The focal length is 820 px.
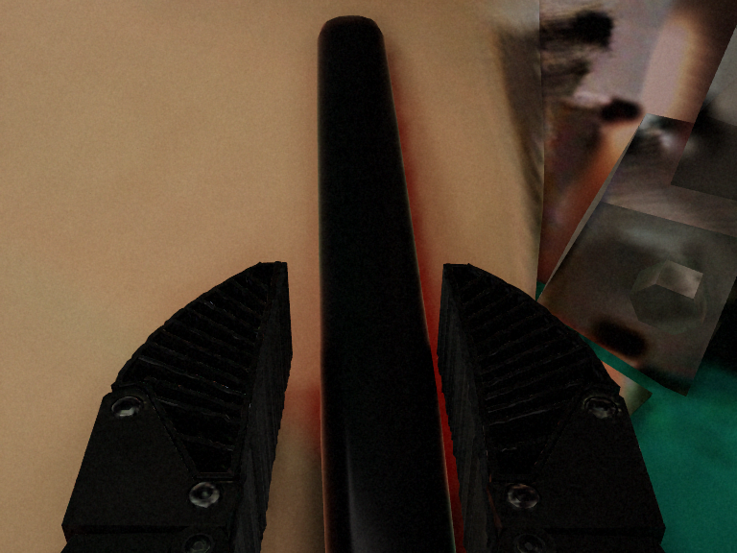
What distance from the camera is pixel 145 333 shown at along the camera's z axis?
20.4 centimetres

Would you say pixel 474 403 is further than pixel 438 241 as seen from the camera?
No

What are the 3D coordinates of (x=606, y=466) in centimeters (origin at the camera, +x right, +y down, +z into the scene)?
(3.7, 2.9, 12.8)

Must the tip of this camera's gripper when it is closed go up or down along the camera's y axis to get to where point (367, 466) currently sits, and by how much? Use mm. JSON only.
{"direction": "down", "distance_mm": 29}

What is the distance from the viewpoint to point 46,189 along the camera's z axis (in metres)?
0.234

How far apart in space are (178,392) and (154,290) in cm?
7.6

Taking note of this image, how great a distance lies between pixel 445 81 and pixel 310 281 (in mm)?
89

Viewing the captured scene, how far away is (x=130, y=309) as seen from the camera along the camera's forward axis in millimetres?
209

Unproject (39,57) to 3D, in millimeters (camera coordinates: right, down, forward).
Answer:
(-108, -72, 270)

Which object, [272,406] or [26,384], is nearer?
[272,406]

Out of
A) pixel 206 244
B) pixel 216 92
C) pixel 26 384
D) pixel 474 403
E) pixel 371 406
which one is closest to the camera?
pixel 474 403

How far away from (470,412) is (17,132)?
17.7 centimetres

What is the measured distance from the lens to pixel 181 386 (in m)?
0.142

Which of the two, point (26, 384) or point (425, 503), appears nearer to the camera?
point (425, 503)

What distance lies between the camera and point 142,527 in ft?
0.388

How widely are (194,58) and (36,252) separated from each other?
88 millimetres

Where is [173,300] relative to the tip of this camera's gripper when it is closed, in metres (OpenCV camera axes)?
(-0.049, -0.001, 0.028)

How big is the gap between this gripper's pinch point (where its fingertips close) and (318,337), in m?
0.025

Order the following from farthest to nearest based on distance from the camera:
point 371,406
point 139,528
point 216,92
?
1. point 216,92
2. point 371,406
3. point 139,528

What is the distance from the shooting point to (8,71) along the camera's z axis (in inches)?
10.45

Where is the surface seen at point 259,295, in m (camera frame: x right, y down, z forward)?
(-0.022, 0.004, 0.169)

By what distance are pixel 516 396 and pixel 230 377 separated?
5.0cm

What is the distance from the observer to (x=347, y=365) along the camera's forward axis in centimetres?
17.5

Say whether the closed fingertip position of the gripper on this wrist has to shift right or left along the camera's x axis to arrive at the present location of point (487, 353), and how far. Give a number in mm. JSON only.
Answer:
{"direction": "right", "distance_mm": 23}

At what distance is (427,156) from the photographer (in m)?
0.242

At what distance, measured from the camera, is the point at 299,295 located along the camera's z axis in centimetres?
21.2
